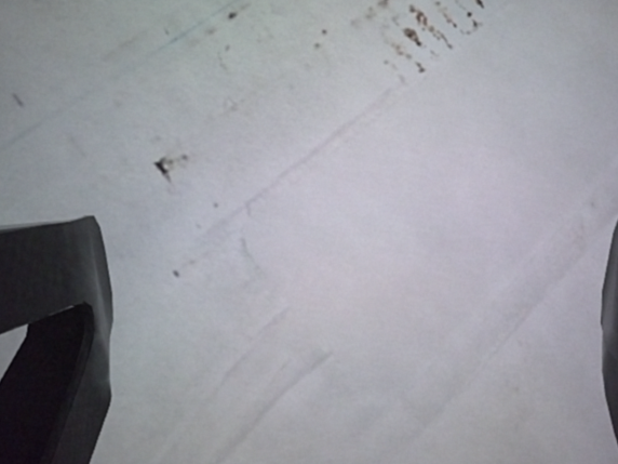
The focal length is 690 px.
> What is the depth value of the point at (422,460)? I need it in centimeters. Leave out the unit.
27.7
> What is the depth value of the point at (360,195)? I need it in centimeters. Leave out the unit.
29.7
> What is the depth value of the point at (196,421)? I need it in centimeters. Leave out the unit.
25.6
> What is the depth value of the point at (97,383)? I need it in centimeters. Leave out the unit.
7.8
